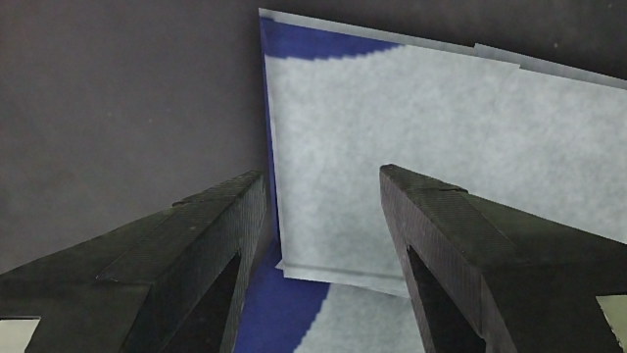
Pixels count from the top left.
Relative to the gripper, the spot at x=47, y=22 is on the left.
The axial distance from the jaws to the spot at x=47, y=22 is 5 cm.
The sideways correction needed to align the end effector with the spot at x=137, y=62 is 5 cm left.
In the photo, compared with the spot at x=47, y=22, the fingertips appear lower.
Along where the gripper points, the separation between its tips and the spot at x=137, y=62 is 5 cm.
